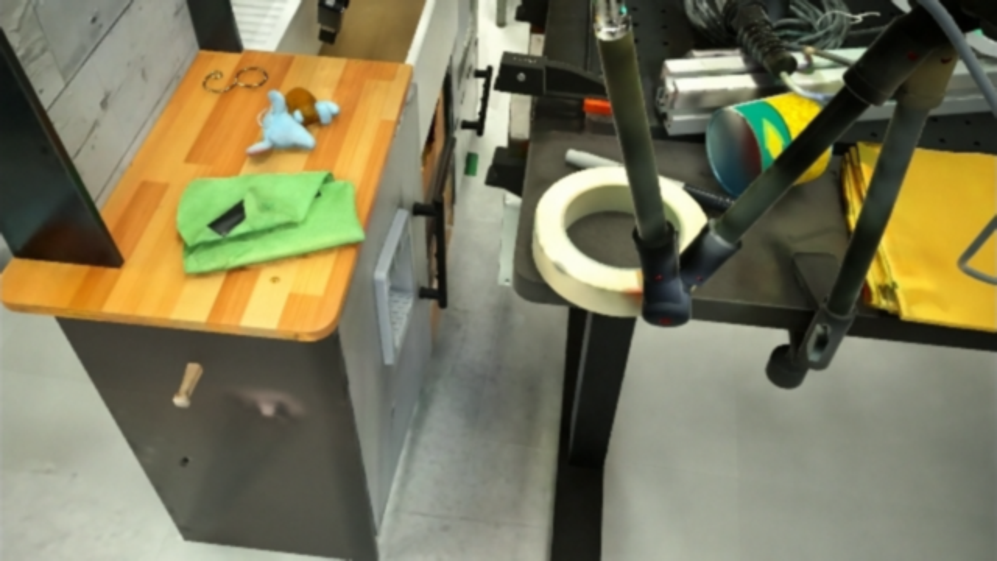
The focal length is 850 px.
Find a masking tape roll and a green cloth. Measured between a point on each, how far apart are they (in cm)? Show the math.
Masking tape roll: at (572, 194), depth ≈ 56.3 cm
Green cloth: at (301, 206), depth ≈ 78.6 cm
Difference across the image ≈ 23.3 cm
Depth difference = 78.6 − 56.3 = 22.3 cm
Distance = √(difference across the image² + depth difference²) = √(23.3² + 22.3²) = 32.3 cm
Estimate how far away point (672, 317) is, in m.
0.477
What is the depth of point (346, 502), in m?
1.036
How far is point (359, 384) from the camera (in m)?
0.908
